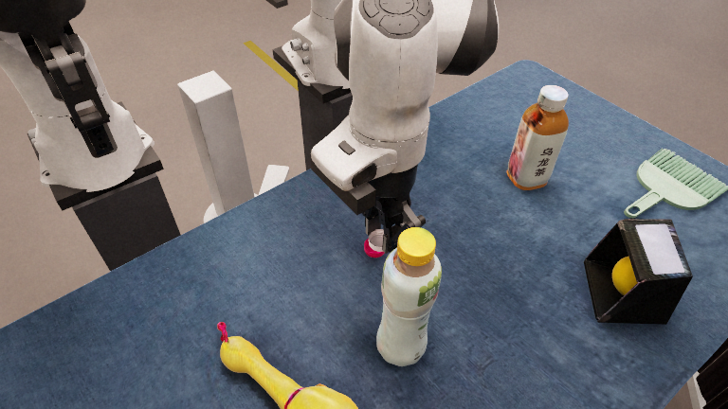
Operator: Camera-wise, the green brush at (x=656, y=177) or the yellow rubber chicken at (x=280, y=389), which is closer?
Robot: yellow rubber chicken
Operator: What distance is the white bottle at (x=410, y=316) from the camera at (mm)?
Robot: 578
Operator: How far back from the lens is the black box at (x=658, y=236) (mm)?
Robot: 677
